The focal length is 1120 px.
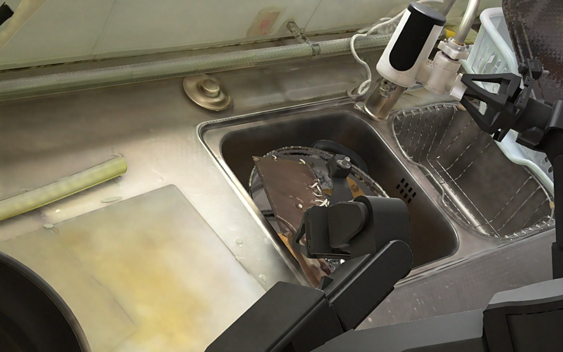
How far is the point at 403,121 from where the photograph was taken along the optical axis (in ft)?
6.701

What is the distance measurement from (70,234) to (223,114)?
16.28 inches

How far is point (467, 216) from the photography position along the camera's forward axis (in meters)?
2.210

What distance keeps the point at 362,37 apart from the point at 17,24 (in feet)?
2.657

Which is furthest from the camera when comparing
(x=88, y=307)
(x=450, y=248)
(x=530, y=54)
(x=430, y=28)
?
(x=530, y=54)

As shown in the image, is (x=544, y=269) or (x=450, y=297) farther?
(x=544, y=269)

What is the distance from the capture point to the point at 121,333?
4.619 ft

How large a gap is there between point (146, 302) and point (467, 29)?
64.5 cm

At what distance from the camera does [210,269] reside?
5.090 feet

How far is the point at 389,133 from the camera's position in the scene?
6.514 feet

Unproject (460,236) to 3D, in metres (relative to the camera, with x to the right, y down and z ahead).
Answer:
(0.299, 0.101, 1.872)

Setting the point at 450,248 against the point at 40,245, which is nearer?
the point at 40,245

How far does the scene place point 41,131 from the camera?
1.596 meters

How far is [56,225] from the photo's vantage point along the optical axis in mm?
1481

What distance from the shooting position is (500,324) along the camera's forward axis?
3.838ft

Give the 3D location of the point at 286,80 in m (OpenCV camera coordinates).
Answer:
(0.008, -0.167, 1.949)

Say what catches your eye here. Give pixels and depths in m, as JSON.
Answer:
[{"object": "wire drainer basket", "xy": [460, 106], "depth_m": 2.135}, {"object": "tap", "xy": [402, 63], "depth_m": 1.715}, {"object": "metal drain stopper disc", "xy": [212, 100], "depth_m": 1.799}, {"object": "green onion", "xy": [103, 174], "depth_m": 1.559}]

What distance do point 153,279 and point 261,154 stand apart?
1.541 feet
